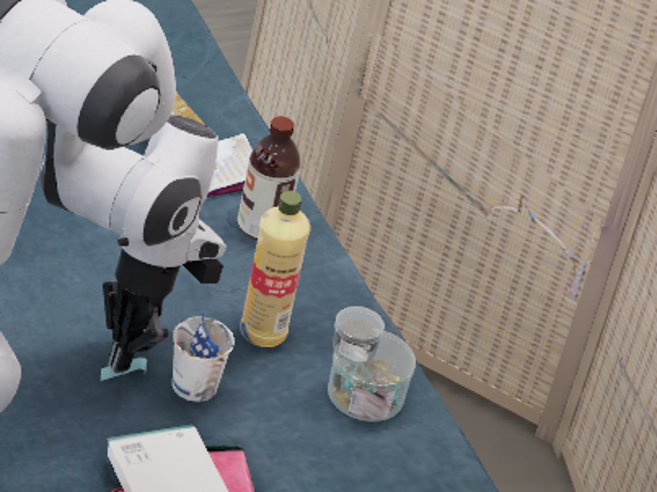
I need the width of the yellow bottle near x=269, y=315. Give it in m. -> 0.06
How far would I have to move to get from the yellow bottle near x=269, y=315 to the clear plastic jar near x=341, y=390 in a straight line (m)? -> 0.14
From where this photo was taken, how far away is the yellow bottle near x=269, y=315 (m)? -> 3.23
